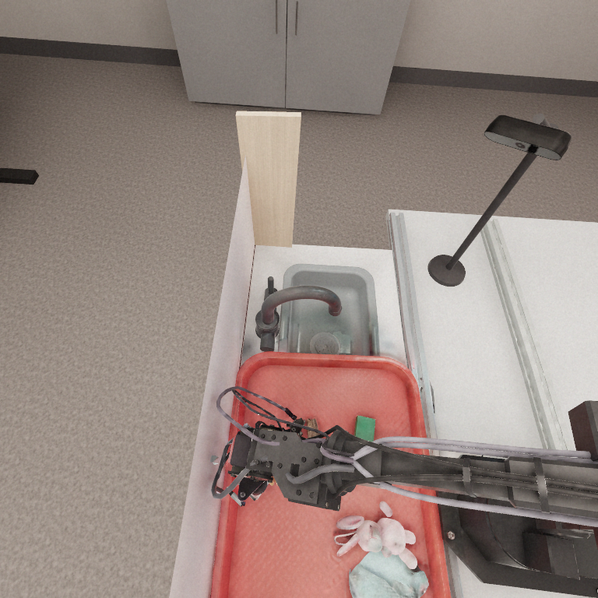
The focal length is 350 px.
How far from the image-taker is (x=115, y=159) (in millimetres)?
1907

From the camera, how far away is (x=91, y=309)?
1445 millimetres

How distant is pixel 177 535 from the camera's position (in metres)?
1.076

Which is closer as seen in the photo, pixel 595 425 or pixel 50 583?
pixel 595 425

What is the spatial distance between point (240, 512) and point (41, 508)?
1020mm

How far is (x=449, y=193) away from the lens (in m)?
1.908

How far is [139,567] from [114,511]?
17.9 cm

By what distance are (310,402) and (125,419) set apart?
3.167ft

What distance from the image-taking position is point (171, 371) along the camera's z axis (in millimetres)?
1333

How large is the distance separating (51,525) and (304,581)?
41.39 inches

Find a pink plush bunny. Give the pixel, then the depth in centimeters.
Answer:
(368, 532), 45.1 centimeters

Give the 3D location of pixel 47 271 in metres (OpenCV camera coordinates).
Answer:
(-1.111, -0.122, 1.527)

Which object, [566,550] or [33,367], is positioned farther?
[33,367]

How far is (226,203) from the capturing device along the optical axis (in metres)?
1.784

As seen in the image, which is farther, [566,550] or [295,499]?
[566,550]

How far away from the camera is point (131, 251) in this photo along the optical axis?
1602mm

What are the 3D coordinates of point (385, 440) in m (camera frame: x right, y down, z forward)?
(0.066, 0.108, 0.264)

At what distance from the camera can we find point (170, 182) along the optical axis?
72.41 inches
